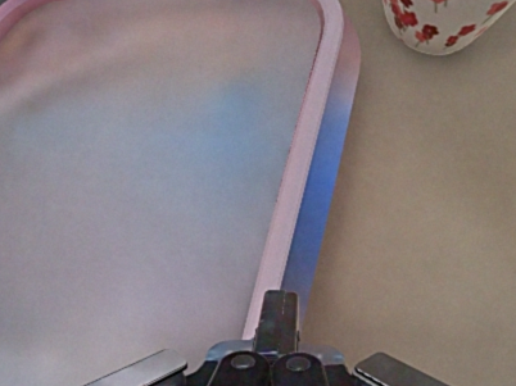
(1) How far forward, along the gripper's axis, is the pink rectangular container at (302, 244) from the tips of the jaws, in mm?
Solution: ~31 millimeters.
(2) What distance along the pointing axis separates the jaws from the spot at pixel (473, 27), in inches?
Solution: ~3.8 inches.
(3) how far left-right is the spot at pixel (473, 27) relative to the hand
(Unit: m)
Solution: 0.095 meters to the right.
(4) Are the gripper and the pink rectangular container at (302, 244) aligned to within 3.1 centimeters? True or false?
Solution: True.
